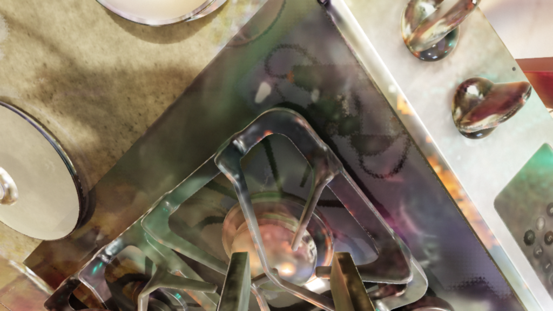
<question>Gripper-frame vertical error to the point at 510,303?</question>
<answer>The up/down offset of the point at 510,303 from the tool axis, in the tool frame, is 13.8 centimetres down.</answer>
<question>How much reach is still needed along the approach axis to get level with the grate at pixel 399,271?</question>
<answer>I'd say 5.1 centimetres.</answer>
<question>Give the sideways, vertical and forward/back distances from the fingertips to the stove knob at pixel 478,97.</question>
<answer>To get to the stove knob at pixel 478,97: 15.0 centimetres to the right, 6.1 centimetres up and 10.0 centimetres forward.</answer>
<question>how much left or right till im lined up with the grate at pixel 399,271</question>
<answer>For the grate at pixel 399,271: 8.9 centimetres to the right.</answer>
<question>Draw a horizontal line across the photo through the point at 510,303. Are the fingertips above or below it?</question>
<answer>In the photo, the fingertips are above the point at 510,303.</answer>
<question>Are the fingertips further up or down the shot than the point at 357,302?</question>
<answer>In the shot, the fingertips appear further up.</answer>
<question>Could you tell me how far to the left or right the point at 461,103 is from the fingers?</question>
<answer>Should be 13.8 centimetres to the right.</answer>
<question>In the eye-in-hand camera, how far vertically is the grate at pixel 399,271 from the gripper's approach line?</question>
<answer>The grate at pixel 399,271 is 6.4 centimetres down.</answer>
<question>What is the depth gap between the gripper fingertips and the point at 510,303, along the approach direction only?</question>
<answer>7.7 centimetres in the pointing direction.</answer>
